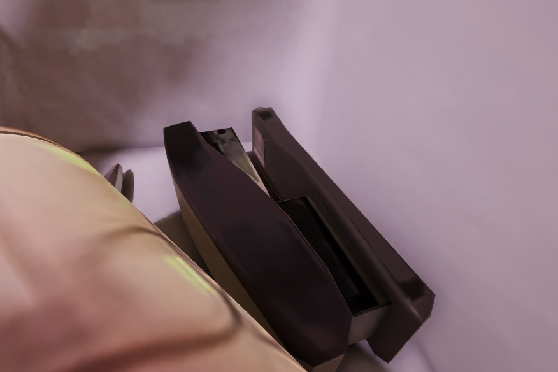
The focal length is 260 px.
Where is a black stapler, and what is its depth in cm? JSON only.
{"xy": [337, 258], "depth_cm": 6.4}
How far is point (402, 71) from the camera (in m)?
0.071
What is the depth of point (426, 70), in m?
0.063
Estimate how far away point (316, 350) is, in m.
0.047
